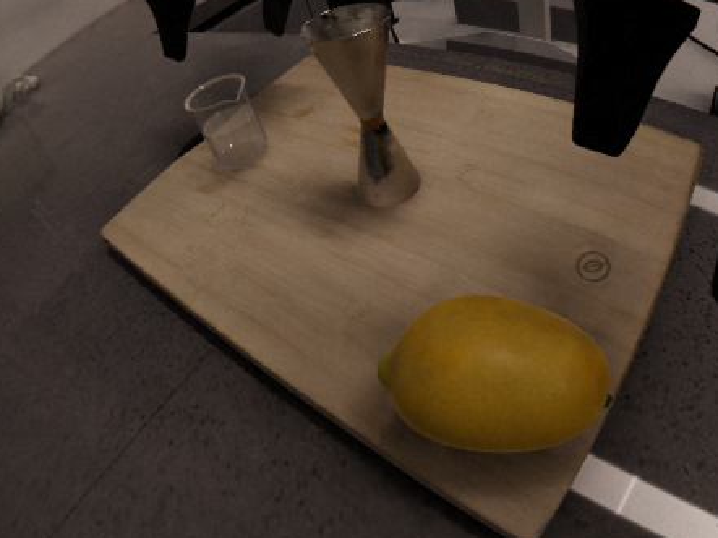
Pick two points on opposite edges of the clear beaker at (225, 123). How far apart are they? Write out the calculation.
Actual span ≈ 4.2 cm
Edges: (202, 135), (254, 109)
Apparent span = √((254 − 202)² + (135 − 109)²) = 58 px
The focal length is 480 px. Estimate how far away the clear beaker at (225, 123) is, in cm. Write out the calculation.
Distance = focal length × actual span / apparent span = 480 × 4.2 / 58 = 34.8 cm
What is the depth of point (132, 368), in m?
0.288
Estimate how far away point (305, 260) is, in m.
0.280
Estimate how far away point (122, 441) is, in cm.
25.5
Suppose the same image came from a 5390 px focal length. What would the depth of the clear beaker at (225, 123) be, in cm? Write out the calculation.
Distance = focal length × actual span / apparent span = 5390 × 4.2 / 58 = 390.3 cm
